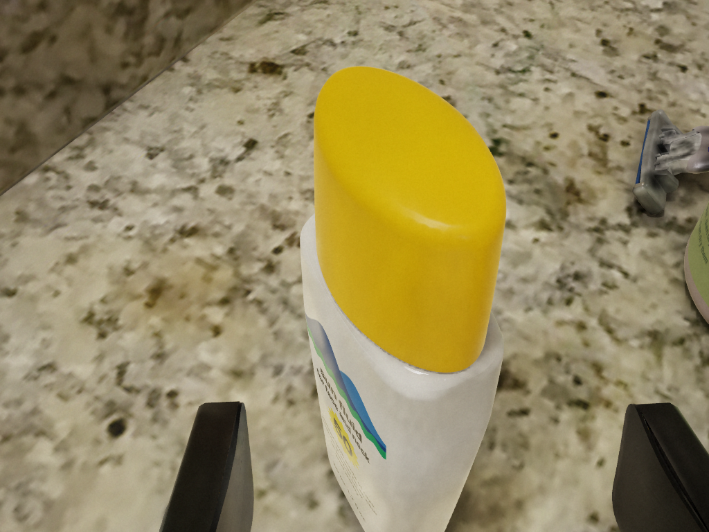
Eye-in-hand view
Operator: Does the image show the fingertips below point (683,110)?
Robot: yes
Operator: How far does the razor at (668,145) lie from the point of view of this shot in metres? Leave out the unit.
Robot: 0.249
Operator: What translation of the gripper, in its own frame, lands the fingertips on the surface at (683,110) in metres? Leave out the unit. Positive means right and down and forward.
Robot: [0.108, -0.008, 0.176]
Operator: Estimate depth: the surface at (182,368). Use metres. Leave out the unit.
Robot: 0.210
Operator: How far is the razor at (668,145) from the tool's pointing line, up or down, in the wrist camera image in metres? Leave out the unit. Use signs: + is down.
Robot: -0.005
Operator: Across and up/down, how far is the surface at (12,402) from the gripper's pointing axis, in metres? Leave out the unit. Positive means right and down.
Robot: [-0.105, 0.044]
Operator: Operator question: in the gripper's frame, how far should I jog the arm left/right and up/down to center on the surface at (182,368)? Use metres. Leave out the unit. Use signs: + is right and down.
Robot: [-0.060, 0.040]
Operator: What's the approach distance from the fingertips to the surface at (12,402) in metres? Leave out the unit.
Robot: 0.068
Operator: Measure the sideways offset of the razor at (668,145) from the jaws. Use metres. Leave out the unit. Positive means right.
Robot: 0.091
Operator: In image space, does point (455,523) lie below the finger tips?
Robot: yes
